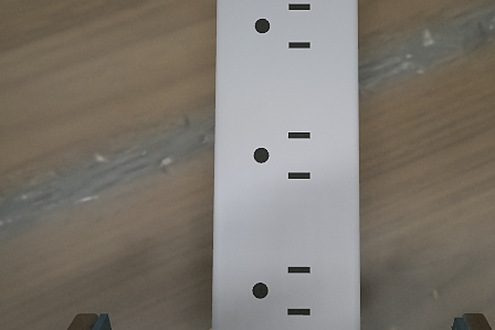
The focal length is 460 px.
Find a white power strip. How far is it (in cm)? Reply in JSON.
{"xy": [273, 12], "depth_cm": 15.0}
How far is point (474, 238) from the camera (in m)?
0.190
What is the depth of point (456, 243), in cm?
19.0
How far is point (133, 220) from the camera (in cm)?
19.1
